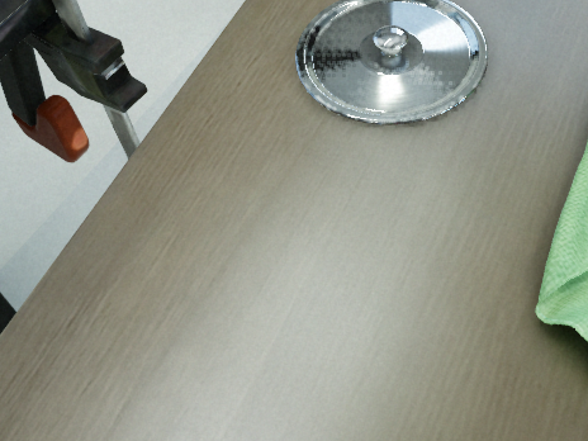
What is the distance between point <164, 333> and the silver pot lid at pixel <399, 36>, measured point to point (mm)? Format: JSON
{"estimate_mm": 184}
What's the camera's distance to the silver pot lid at pixel <399, 36> (mm)? Format: JSON
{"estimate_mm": 399}
Of the two, point <212, 20> and point <13, 331>, which one is farther back? Format: JSON
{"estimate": "point <212, 20>"}
What depth does the camera see point <83, 39> at (mm)? Format: JSON
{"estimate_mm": 456}
closer to camera: point <51, 5> or point <352, 218>? Format: JSON
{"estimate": "point <352, 218>"}
what is distance of point <374, 55> to the camera
Answer in mm. Format: JSON
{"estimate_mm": 410}
